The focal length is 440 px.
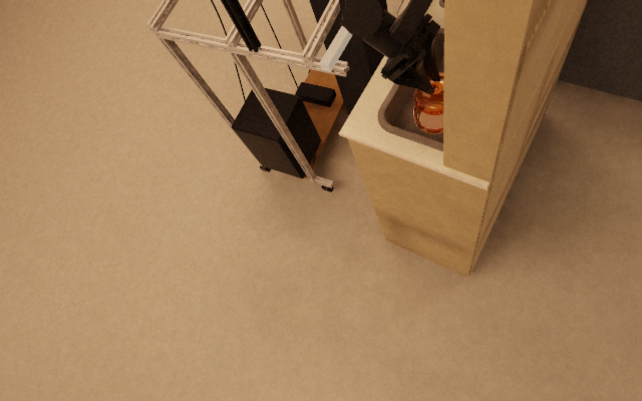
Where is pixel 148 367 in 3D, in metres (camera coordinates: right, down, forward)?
(-0.570, 0.553, 1.453)

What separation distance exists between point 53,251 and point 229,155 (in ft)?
2.62

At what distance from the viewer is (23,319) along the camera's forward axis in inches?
64.96

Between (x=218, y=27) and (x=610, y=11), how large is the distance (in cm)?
151.9

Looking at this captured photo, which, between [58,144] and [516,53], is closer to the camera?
[516,53]

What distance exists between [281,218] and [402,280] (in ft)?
1.55

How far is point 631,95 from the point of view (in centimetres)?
138.4

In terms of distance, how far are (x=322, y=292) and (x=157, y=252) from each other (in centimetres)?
65.0

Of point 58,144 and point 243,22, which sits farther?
point 58,144

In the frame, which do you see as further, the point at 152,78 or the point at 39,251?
the point at 152,78

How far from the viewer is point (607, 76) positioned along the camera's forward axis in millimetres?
1371

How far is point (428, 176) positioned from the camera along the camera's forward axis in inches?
31.78

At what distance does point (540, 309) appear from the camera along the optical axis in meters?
1.23

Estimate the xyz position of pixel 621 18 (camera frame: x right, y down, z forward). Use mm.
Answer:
(819, -496, 1196)

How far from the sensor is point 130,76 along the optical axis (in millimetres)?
2019

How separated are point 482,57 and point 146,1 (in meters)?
2.20

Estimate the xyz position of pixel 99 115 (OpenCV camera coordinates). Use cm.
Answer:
(-99.4, -38.1, 197.0)

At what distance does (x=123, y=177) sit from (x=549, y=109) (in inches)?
63.53

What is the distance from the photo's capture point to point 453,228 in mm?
984

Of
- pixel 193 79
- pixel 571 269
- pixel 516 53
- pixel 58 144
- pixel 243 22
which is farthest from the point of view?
pixel 58 144

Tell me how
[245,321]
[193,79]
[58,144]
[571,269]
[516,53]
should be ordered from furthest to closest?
1. [58,144]
2. [245,321]
3. [571,269]
4. [193,79]
5. [516,53]

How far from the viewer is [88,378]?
1.49m

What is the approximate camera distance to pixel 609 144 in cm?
136.1
